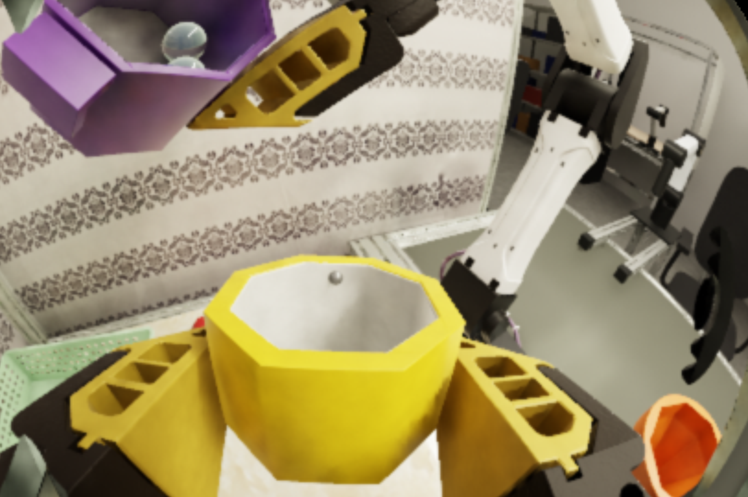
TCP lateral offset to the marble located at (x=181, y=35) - Left by 4.8 cm
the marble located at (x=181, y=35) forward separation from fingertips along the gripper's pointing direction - 3.3 cm
